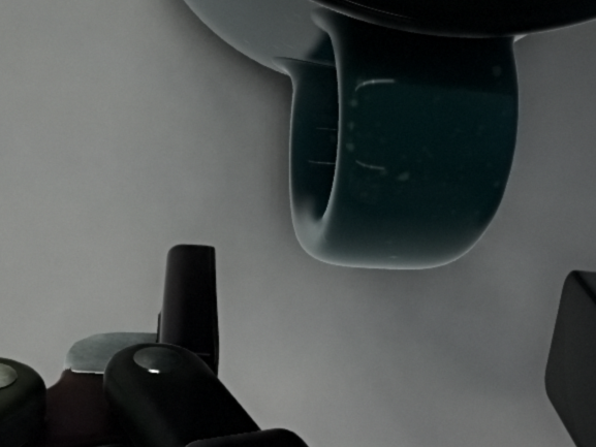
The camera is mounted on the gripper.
From this vantage point, how far off is the point at <342, 313>? -> around 230 mm
More than 60 mm between the camera and the point at <133, 385>? Yes or no? -> yes
Measure how far the point at <545, 332> and the point at <342, 313> are from each other. -> around 44 mm
